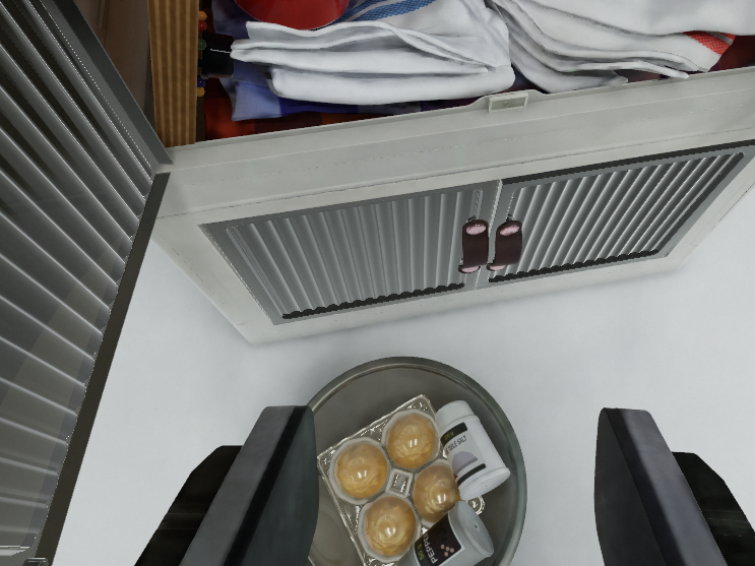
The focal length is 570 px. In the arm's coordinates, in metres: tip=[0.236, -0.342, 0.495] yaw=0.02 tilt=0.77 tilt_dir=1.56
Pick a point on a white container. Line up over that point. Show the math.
White container: at (475, 459)
Where the gripper would land: (436, 507)
Offset right in the picture ≈ 0.031 m
Offset up in the picture ≈ 0.033 m
Picture right, in the arm's axes = (cos(yaw), sin(yaw)) = (cos(0.02), sin(0.02)) = (1.000, 0.020)
Picture up, in the arm's axes = (-sin(yaw), cos(yaw)) = (-0.020, 1.000)
Move = offset right * picture right + offset up * picture up = 0.031 * (1.000, 0.020) + 0.033 * (-0.020, 1.000) = (0.030, 0.034) m
Target = tip + move = (0.236, -0.342) + (0.030, 0.034) = (0.266, -0.308) m
Distance to move = sqrt(0.030^2 + 0.034^2) = 0.045 m
Lined up before moving (within 0.02 m)? 0.045 >= 0.02, so no
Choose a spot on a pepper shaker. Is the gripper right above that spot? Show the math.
Pepper shaker: at (434, 555)
Where the gripper would land: (436, 507)
Offset right in the picture ≈ -0.001 m
Offset up in the picture ≈ -0.032 m
Picture right, in the arm's axes = (cos(yaw), sin(yaw)) = (cos(0.02), sin(0.02)) = (1.000, 0.020)
Picture up, in the arm's axes = (-sin(yaw), cos(yaw)) = (-0.020, 1.000)
Move = offset right * picture right + offset up * picture up = -0.001 * (1.000, 0.020) + (-0.032) * (-0.020, 1.000) = (0.000, -0.032) m
Target = tip + move = (0.236, -0.342) + (0.000, -0.032) = (0.236, -0.374) m
Distance to move = sqrt(0.000^2 + (-0.032)^2) = 0.032 m
Lined up (within 0.02 m)? 0.032 >= 0.02, so no
